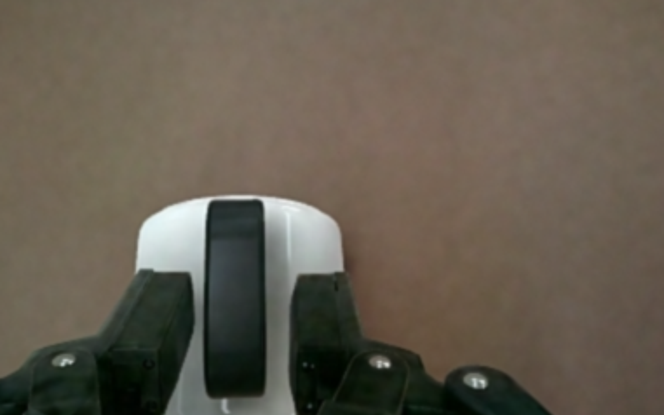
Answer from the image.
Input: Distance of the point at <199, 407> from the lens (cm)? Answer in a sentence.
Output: The distance from the camera to the point at <199, 407> is 18.6 cm.
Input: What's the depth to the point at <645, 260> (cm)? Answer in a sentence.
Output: Measured from the camera, the point at <645, 260> is 30.7 cm away.
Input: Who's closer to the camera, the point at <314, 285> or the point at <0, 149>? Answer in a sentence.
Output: Of the two, the point at <314, 285> and the point at <0, 149>, the one nearest the camera is the point at <314, 285>.
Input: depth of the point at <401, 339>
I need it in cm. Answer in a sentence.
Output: The z-distance from the camera to the point at <401, 339> is 28.6 cm.
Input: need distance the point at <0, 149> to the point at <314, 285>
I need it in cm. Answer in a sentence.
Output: The vector from the point at <0, 149> to the point at <314, 285> has a length of 21.2 cm.
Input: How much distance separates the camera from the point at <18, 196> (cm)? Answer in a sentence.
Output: The point at <18, 196> is at a depth of 28.6 cm.
